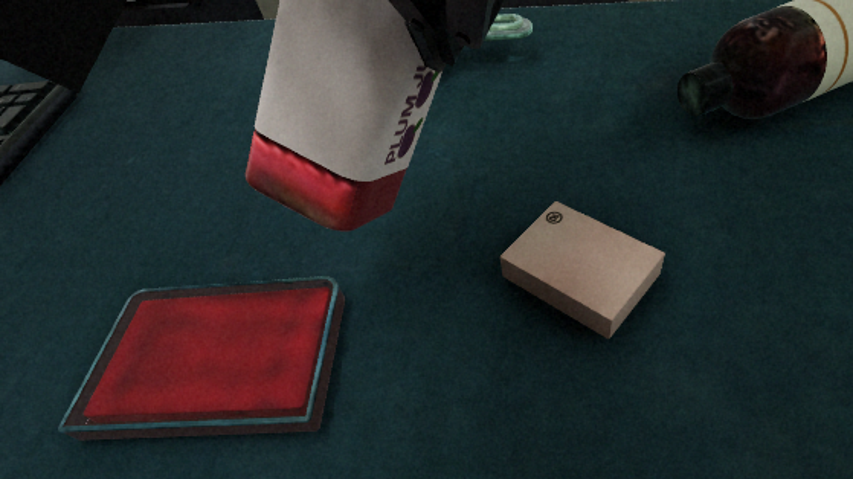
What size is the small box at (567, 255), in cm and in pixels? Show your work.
Physical size: about 7.3 cm
Edge pixels: (525, 230), (640, 298)
Size in the image = sqrt((640 - 525)^2 + (298 - 230)^2) = 134 px
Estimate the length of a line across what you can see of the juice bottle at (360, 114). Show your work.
Physical size: about 6.8 cm
Edge pixels: (261, 94), (422, 127)
Size in the image = sqrt((422 - 261)^2 + (127 - 94)^2) = 164 px
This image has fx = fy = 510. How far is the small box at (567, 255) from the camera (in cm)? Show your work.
Depth = focal length * physical size / size in the image = 510 * 7.3 / 134 = 27.8 cm
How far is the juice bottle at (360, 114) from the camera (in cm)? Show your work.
Depth = focal length * physical size / size in the image = 510 * 6.8 / 164 = 21.1 cm
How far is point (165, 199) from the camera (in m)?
0.378
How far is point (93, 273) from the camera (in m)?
0.338
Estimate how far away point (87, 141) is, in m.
0.438
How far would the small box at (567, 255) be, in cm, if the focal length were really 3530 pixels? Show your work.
Depth = focal length * physical size / size in the image = 3530 * 7.3 / 134 = 192.3 cm
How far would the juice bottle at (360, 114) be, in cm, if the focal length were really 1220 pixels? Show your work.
Depth = focal length * physical size / size in the image = 1220 * 6.8 / 164 = 50.6 cm
